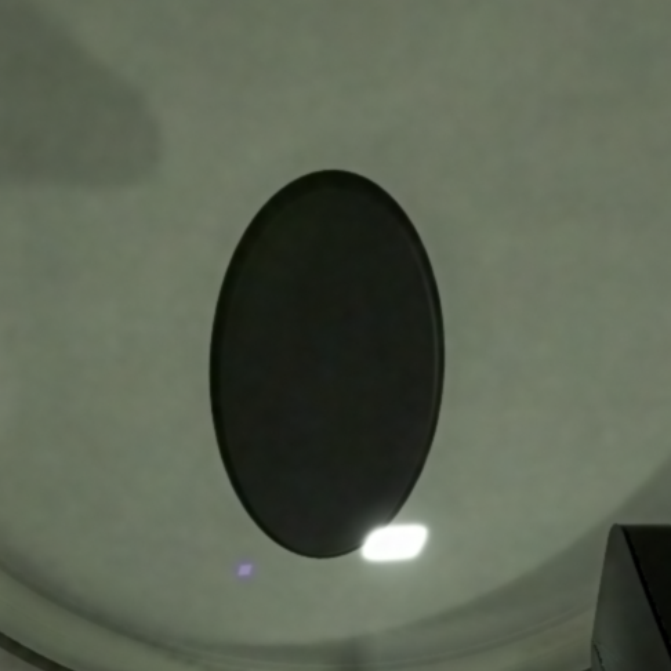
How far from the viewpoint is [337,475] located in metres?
0.16

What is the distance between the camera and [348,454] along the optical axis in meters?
0.16

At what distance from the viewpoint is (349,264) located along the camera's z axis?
0.485 ft

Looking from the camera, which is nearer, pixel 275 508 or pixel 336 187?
pixel 336 187

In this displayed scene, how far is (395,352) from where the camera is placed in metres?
0.15

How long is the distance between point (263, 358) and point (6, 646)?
4.84 inches

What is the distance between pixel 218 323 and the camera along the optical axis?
15.2 cm

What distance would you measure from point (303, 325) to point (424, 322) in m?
0.02

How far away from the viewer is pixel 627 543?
98 mm

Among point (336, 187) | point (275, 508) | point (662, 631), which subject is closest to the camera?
point (662, 631)

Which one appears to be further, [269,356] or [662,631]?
[269,356]

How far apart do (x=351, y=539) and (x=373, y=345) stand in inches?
1.34

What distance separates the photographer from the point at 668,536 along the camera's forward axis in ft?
0.33

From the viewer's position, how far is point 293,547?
0.551ft

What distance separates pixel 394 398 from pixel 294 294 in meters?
0.02

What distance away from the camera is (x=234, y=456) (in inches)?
6.33

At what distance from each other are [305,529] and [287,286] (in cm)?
4.1

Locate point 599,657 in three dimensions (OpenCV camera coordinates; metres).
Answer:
(0.027, 0.033, 0.109)

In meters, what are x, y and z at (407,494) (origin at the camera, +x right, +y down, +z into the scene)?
(0.011, 0.025, 0.165)

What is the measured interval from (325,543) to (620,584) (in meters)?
0.07

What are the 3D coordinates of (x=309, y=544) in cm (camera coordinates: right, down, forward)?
(-0.4, 3.3, 16.8)

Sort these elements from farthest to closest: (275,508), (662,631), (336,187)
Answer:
(275,508) > (336,187) > (662,631)

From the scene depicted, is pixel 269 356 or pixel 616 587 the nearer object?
pixel 616 587
